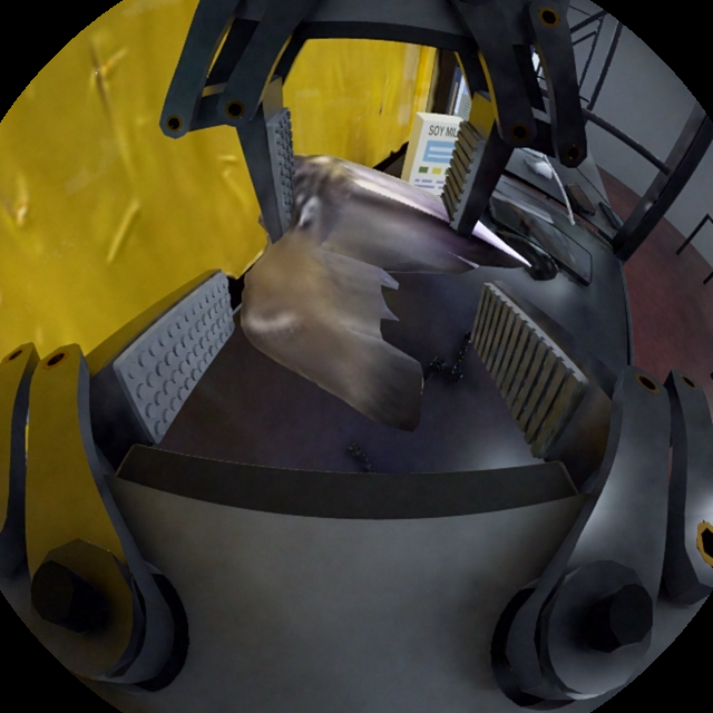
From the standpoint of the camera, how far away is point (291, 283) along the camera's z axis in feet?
0.307

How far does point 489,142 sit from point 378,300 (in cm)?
6.3

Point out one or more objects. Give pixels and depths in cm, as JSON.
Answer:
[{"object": "crumpled wrapper", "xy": [340, 247], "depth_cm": 9.6}]

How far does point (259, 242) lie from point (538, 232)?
34.9 centimetres

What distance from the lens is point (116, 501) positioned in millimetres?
20

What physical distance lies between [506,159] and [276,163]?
0.072m

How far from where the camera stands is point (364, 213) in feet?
0.299

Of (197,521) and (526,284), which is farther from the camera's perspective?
(526,284)

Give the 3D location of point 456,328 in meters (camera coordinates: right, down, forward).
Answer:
(0.088, -0.025, 0.250)

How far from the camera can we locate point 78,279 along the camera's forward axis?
12.9 centimetres

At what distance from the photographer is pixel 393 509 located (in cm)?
2.4

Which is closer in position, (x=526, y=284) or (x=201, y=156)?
(x=201, y=156)

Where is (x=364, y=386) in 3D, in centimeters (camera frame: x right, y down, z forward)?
(0.2, 0.8, 8.0)

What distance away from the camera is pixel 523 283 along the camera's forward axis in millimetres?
282

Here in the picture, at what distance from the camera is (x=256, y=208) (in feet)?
0.836

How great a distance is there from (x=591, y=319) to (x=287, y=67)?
367 millimetres

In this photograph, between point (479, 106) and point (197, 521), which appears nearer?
point (197, 521)

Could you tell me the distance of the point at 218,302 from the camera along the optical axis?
0.273 ft
